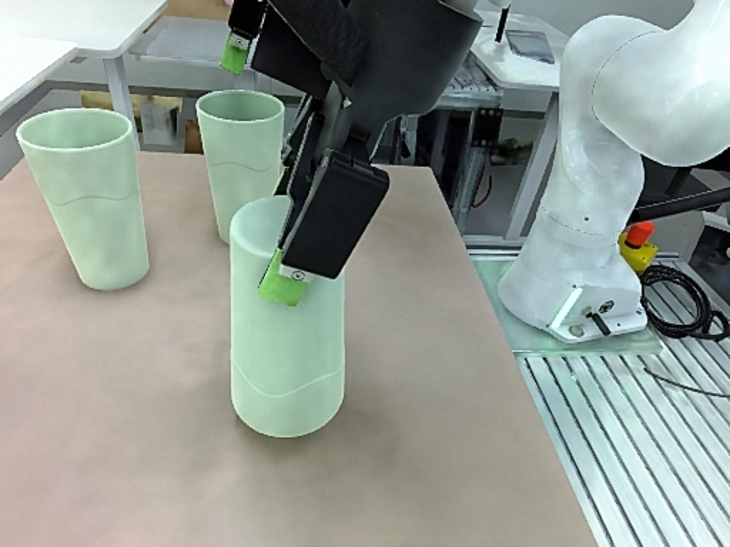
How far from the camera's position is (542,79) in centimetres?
166.6

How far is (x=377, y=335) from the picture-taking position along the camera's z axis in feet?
1.60

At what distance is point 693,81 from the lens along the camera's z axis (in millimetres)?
441

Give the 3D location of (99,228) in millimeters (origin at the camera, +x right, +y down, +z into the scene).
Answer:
(-243, -41, 442)

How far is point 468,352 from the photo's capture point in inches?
19.05

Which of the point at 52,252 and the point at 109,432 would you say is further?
the point at 52,252

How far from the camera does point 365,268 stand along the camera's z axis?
22.45 inches

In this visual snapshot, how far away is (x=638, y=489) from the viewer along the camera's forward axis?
0.55 metres

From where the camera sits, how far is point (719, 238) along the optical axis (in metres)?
1.02

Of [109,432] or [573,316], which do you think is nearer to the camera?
[109,432]

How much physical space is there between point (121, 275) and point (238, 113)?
0.22 m

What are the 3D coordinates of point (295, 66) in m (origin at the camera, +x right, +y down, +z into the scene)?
(-0.029, -0.088, 0.205)

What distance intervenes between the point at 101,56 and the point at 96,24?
0.21 meters

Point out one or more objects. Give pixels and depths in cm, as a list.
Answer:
- green cup [62,143]: 45.3 cm

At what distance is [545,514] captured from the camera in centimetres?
36.4

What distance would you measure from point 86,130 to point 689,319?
2.913 ft

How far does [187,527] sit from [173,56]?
1.34 m

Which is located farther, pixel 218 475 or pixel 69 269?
pixel 69 269
